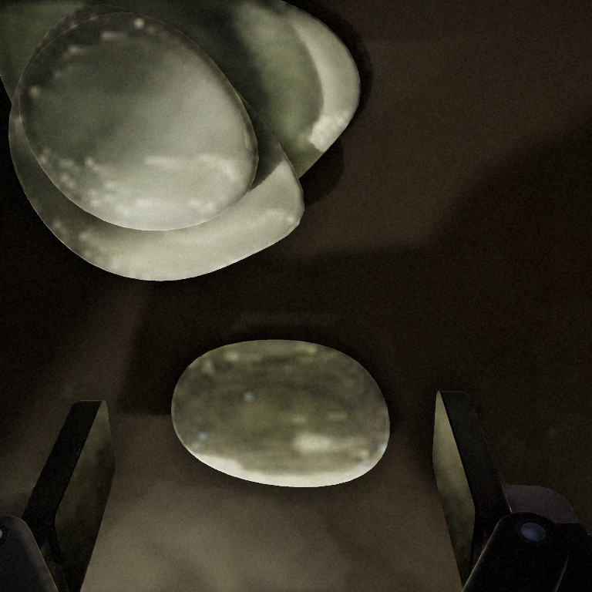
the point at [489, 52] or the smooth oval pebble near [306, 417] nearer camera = smooth oval pebble near [306, 417]
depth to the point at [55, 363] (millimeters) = 184
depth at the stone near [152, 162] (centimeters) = 14
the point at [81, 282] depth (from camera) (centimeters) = 19
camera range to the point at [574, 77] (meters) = 0.20
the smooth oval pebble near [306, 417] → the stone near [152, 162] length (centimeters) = 7
